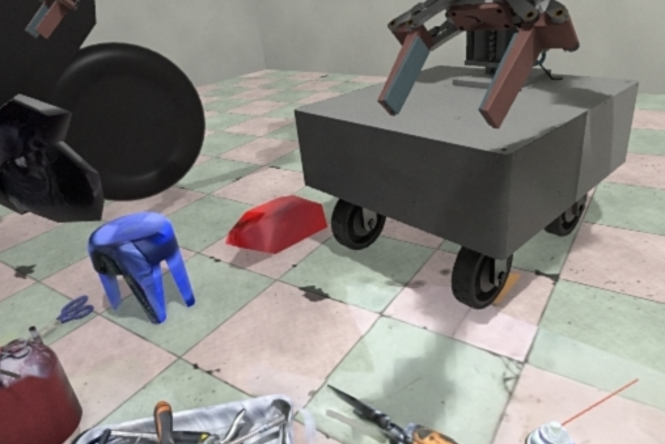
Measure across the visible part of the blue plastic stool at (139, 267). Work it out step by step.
True size ≈ 25.4 cm
Edges: (122, 216), (158, 323)
Size in the image = √((158 - 122)² + (323 - 216)²) = 113 px
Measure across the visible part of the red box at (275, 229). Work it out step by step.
True size ≈ 13.9 cm
Edges: (264, 203), (285, 249)
Size in the image = √((285 - 264)² + (249 - 203)²) = 51 px
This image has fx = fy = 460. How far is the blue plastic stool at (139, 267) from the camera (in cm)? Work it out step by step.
Distance = focal length × true size / size in the image = 460 × 25.4 / 113 = 103.4 cm
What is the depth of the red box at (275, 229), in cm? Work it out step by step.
Distance = focal length × true size / size in the image = 460 × 13.9 / 51 = 125.4 cm
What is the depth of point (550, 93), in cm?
100.9
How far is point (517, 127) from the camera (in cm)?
82.3
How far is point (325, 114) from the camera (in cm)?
102.2
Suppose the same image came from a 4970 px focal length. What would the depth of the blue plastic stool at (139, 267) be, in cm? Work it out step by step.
Distance = focal length × true size / size in the image = 4970 × 25.4 / 113 = 1117.2 cm
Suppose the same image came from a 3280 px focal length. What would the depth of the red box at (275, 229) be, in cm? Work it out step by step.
Distance = focal length × true size / size in the image = 3280 × 13.9 / 51 = 894.0 cm
